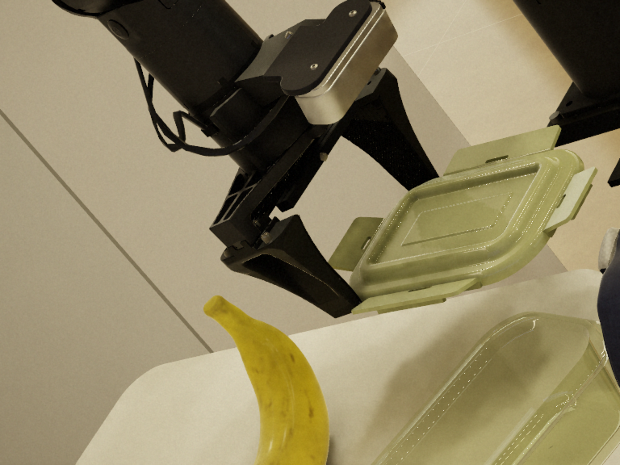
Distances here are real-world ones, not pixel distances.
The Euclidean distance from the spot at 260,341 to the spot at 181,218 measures 2.1 ft.
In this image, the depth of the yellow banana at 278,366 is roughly 4.0 ft.
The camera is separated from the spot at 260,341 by 4.1 ft.
